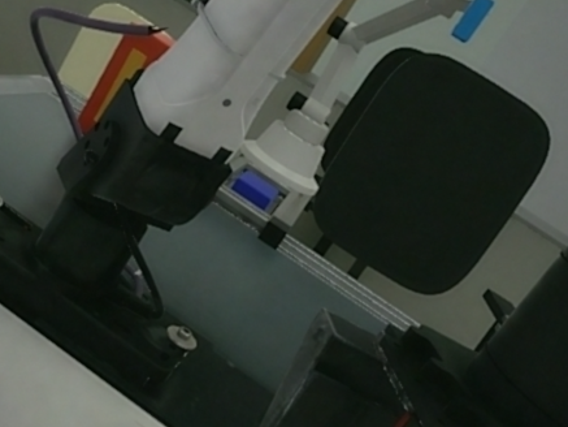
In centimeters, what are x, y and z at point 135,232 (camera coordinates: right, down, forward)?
(-10.1, 1.3, 49.8)

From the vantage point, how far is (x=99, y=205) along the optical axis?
18.92 inches

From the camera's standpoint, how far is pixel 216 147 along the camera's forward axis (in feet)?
1.496

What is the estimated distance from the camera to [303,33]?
1.398ft

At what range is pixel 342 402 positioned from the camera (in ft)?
0.944

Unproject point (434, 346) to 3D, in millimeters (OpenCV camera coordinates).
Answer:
(48, 43, 252)

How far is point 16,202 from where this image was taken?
622 millimetres

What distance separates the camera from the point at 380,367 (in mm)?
289

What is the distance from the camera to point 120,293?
1.667ft

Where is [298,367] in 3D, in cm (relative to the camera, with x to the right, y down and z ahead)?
(0.5, 5.9, 29.2)

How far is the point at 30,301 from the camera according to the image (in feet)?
1.618

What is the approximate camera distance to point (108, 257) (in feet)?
1.611
